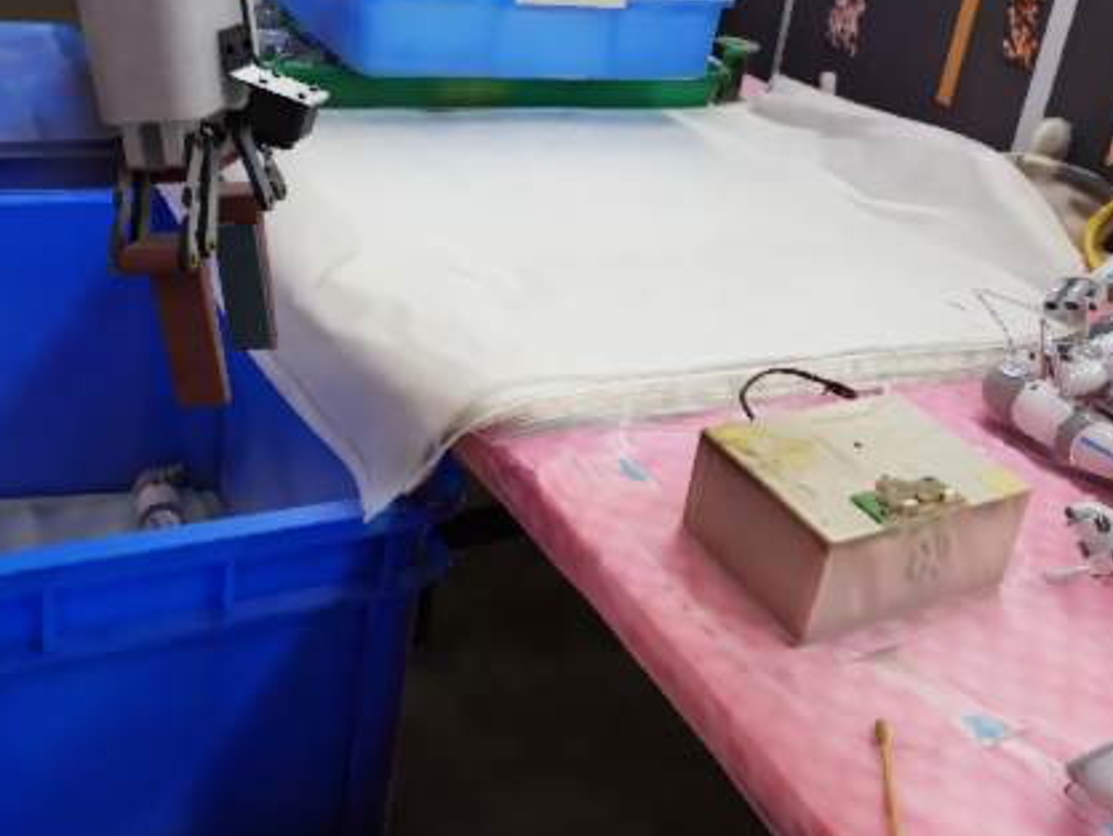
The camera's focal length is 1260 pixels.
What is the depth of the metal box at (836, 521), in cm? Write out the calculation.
Real span ≈ 15.0 cm
Edge pixels: (702, 546), (1030, 485)
Apparent span = √((1030 - 702)² + (546 - 485)²) = 334 px
Depth = focal length × real span / apparent span = 1260 × 15.0 / 334 = 56.6 cm
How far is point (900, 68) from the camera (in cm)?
124.2
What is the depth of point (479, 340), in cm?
68.4
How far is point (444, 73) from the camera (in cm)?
105.3
